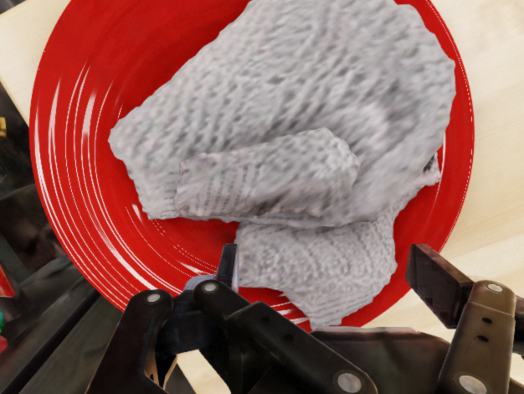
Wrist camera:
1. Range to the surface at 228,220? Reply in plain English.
From the lens, the surface at 228,220 is about 0.181 meters away.
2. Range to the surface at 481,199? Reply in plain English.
From the lens, the surface at 481,199 is about 0.211 meters away.
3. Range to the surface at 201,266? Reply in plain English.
From the lens, the surface at 201,266 is about 0.221 meters away.
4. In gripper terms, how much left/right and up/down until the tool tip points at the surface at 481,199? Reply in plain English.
The lateral and vertical move bringing the gripper in line with the surface at 481,199 is 0.123 meters right and 0.012 meters up.
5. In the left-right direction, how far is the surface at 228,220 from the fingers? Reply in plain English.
The TCP must translate sideways to align with the surface at 228,220, by 0.051 meters left.
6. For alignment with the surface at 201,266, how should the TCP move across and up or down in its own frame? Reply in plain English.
To line the gripper up with the surface at 201,266 in its own frame, it should move 0.075 meters left and 0.037 meters down.
